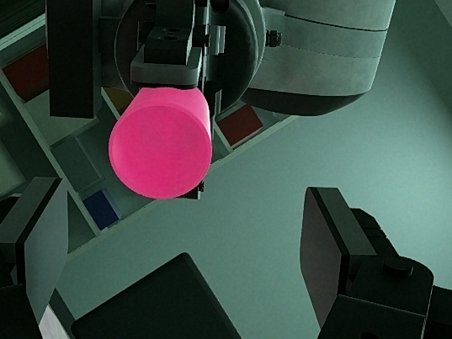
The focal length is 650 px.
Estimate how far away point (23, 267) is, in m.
0.118
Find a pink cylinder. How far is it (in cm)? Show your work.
Position in the image: (146, 153)
Edges: (160, 87), (160, 198)
Size in pixels = 198 - 87 = 111 px
Actual size: about 3.5 cm
Distance = focal length * actual size / size in pixels = 650 * 3.5 / 111 = 20.5 cm
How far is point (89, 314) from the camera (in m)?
1.702
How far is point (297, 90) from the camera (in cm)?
44.4
